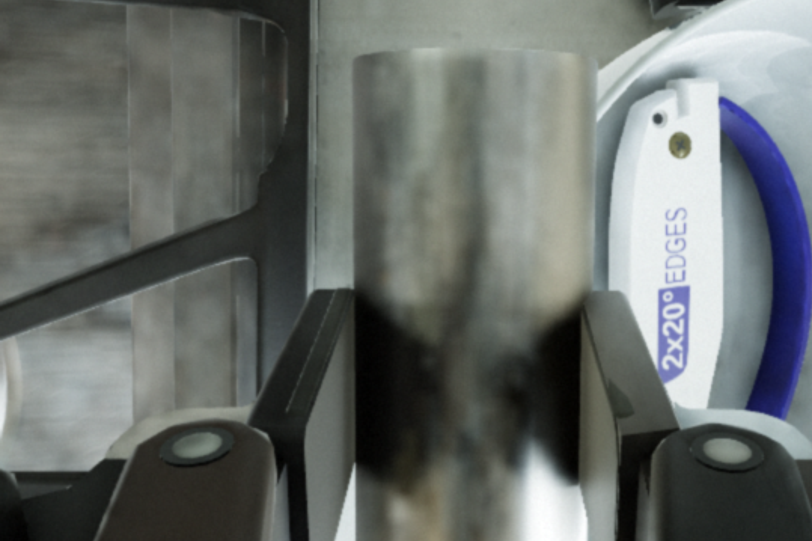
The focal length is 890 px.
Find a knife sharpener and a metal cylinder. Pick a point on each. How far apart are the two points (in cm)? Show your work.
Knife sharpener: pixel (648, 255), depth ≈ 24.4 cm
Metal cylinder: pixel (491, 187), depth ≈ 10.0 cm
Difference across the image ≈ 4.5 cm
Depth difference = 24.4 - 10.0 = 14.4 cm
Total distance = √(difference across the image² + depth difference²) = √(4.5² + 14.4²) = 15.1 cm
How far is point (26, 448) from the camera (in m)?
0.289
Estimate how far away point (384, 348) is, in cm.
10.6
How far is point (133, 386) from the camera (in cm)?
28.9
